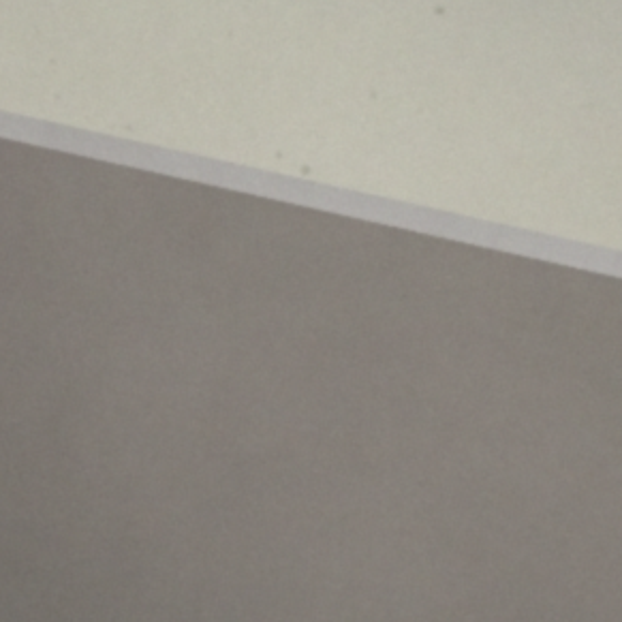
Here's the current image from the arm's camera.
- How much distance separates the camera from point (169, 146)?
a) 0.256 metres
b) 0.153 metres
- a
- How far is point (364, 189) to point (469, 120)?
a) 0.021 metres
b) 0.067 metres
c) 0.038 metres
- a
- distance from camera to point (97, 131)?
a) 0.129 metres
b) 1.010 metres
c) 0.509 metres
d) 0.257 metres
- d
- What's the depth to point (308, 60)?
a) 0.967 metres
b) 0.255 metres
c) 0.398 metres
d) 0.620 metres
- b
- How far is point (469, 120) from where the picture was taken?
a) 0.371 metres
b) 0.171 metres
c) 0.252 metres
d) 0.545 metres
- c
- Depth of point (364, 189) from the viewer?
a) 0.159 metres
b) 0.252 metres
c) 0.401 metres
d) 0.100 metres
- b
